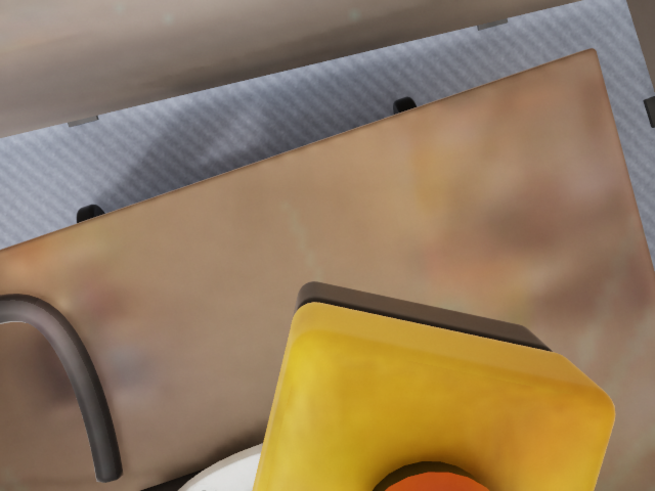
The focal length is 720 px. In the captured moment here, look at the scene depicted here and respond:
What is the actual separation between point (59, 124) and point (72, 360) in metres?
0.600

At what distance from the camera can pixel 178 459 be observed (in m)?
0.418

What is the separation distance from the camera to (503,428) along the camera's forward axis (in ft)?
0.508

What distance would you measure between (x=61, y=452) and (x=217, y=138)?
0.605m

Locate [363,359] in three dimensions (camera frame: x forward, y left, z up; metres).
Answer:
(0.152, -0.008, -0.024)

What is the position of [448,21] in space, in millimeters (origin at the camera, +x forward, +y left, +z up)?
(816, -138, 255)

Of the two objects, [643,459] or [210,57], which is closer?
[643,459]

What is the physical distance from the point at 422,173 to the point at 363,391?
0.259m

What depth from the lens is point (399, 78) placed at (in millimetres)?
957

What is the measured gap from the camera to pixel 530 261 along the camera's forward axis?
408mm

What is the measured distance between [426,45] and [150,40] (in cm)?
53.6

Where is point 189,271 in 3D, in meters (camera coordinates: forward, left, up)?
(0.401, 0.077, -0.015)

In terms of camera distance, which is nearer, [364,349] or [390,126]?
[364,349]

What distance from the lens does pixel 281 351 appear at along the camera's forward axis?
410 mm

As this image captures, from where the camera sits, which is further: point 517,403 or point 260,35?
point 260,35

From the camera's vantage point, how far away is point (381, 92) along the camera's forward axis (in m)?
0.959

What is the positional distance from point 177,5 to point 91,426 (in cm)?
24.4

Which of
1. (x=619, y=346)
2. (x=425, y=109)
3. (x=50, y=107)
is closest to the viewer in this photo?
(x=425, y=109)

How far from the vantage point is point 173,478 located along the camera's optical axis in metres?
0.419

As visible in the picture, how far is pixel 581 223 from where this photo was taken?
0.406 m

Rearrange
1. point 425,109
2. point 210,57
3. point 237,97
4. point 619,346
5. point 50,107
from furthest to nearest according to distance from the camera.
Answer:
point 237,97 → point 50,107 → point 210,57 → point 619,346 → point 425,109

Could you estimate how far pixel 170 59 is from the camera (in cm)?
60.3

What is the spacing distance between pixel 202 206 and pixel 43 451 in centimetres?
17.0
